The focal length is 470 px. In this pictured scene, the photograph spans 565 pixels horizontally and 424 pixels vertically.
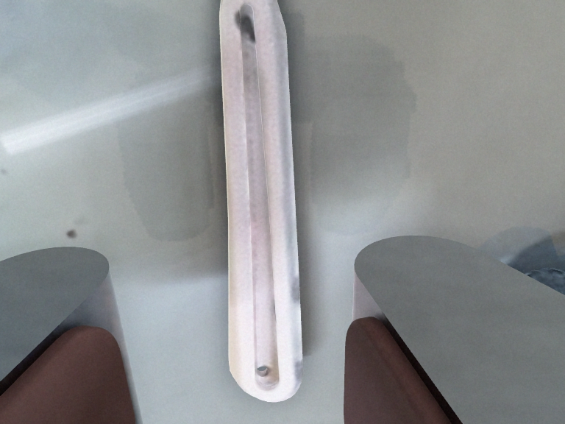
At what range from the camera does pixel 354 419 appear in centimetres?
6.7

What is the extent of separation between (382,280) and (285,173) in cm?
3.6

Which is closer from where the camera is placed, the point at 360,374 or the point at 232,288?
the point at 360,374

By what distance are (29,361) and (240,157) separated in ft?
0.17

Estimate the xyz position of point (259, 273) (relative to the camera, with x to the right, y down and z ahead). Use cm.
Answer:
(-0.5, 1.4, 10.4)

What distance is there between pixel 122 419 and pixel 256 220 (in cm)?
4.6

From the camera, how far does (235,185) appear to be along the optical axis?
3.71 inches

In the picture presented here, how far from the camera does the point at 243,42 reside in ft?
0.28

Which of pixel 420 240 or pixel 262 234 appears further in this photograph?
pixel 262 234

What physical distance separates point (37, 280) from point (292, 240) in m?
0.05

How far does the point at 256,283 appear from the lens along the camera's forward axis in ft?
0.34

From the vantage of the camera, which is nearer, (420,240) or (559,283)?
(420,240)

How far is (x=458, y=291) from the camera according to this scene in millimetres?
61

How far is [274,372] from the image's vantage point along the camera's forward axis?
0.377 feet

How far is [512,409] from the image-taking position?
1.72 inches

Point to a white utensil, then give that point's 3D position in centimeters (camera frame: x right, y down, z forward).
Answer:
(251, 135), at (-0.6, -1.5, 9.2)

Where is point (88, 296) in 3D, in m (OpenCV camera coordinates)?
(-0.026, 0.011, 0.064)

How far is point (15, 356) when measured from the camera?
0.173 feet
